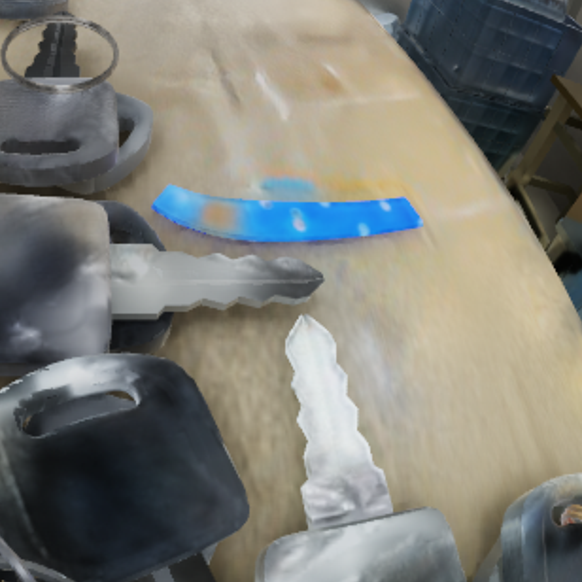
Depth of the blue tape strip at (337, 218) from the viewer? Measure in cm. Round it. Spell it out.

ten centimetres

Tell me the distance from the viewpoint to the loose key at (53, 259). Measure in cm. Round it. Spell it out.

six centimetres

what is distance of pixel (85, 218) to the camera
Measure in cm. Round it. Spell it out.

seven centimetres

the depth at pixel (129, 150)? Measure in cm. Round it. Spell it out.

nine centimetres

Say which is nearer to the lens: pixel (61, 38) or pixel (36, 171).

pixel (36, 171)

